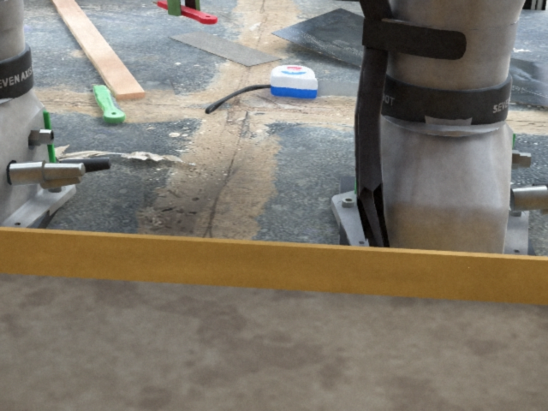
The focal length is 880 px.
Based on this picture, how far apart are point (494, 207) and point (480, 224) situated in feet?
0.060

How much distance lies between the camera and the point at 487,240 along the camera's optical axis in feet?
2.367

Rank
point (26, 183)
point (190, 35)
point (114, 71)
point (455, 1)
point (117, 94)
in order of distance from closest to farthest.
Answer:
1. point (455, 1)
2. point (26, 183)
3. point (117, 94)
4. point (114, 71)
5. point (190, 35)

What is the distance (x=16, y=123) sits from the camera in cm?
80.0

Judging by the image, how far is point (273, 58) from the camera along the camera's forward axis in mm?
1314

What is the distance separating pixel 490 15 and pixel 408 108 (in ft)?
0.333

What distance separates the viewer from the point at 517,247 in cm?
77.1

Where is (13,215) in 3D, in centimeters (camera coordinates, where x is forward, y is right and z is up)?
(80.3, -23.7, -0.9)

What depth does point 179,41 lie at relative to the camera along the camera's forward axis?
4.556 ft

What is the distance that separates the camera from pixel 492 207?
72.0 centimetres

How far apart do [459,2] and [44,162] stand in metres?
0.382

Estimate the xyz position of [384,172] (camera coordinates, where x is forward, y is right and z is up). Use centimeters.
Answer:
(75.2, 9.4, 2.8)

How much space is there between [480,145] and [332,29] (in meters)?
0.705

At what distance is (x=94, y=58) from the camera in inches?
50.07

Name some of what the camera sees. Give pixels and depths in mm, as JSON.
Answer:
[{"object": "red utility knife", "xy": [201, 19], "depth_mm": 1203}, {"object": "dark rectangular panel", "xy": [348, 49], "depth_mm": 1338}, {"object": "light wooden strip", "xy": [118, 85], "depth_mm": 1167}, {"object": "green utility knife", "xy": [110, 101], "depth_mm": 1106}, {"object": "beige twisted strip", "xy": [81, 154], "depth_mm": 957}, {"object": "grey brown laminate strip", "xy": [230, 53], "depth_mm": 1333}]

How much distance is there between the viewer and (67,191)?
855 millimetres

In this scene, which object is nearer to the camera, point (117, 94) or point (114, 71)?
point (117, 94)

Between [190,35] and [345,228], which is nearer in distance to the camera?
[345,228]
